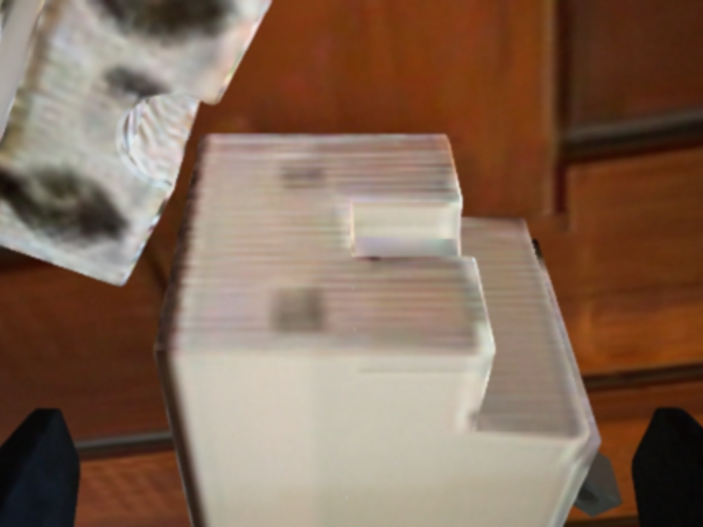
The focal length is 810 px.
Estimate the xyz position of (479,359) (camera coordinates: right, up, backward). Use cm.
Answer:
(1.2, -0.9, -7.9)

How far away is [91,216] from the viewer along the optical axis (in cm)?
6.8

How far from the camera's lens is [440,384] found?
3.23 inches

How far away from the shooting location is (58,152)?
0.207ft

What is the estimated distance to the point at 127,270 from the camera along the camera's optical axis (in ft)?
0.237

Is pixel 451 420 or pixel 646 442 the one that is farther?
pixel 646 442

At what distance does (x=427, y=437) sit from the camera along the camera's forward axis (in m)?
0.089

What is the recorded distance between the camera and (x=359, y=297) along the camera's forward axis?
8.3 cm

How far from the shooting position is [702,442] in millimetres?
96

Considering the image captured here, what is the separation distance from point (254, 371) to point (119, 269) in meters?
0.017

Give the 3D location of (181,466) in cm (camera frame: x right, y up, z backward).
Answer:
(-1.9, -2.3, -9.2)

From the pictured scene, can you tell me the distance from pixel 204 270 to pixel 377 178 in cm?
2.4

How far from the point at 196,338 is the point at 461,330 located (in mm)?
26

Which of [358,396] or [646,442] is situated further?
[646,442]

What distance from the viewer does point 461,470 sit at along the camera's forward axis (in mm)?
93

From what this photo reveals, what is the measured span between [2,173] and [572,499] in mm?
75
